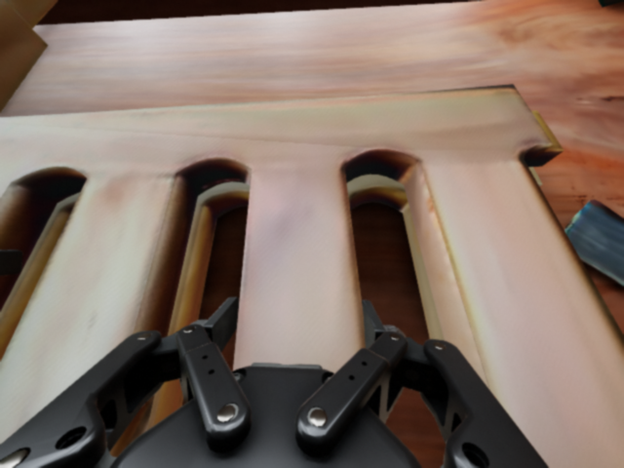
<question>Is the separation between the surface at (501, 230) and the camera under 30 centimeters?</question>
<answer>yes</answer>
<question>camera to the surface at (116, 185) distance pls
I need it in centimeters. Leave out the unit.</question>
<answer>18.3</answer>
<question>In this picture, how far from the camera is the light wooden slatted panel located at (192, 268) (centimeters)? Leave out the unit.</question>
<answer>19.4</answer>
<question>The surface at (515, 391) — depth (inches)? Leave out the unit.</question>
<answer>4.6</answer>
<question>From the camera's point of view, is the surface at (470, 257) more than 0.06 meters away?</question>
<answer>yes</answer>
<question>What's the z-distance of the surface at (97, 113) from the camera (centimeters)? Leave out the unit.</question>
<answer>22.4</answer>
